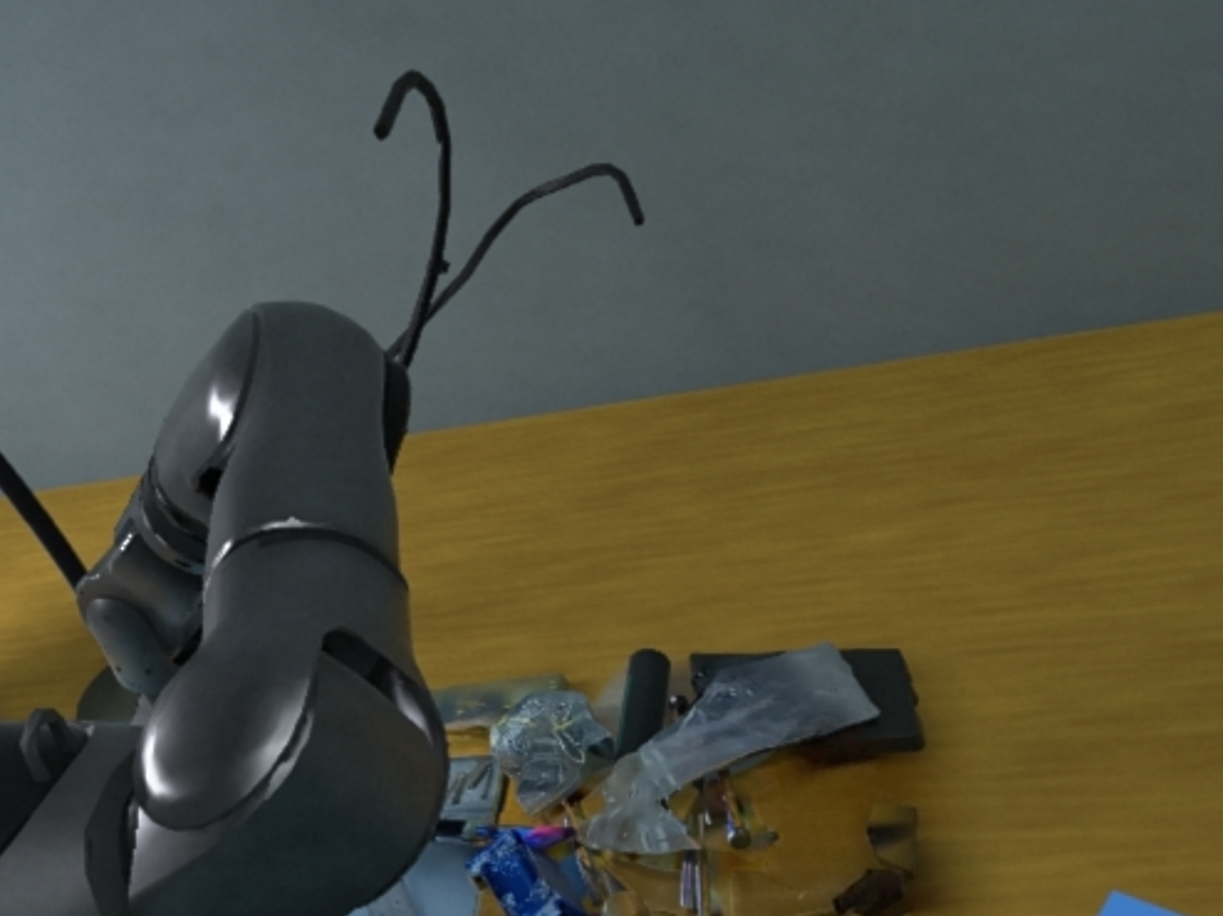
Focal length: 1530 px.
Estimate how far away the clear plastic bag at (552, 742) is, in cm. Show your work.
True span ≈ 6.5 cm
Opposite edges: (505, 774), (596, 713)
Span in pixels = √((596 − 505)² + (774 − 713)²) = 110 px
Depth = focal length × true span / span in pixels = 1530 × 6.5 / 110 = 90.4 cm
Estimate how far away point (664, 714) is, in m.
0.883
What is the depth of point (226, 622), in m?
0.475
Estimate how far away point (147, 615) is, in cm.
71.7
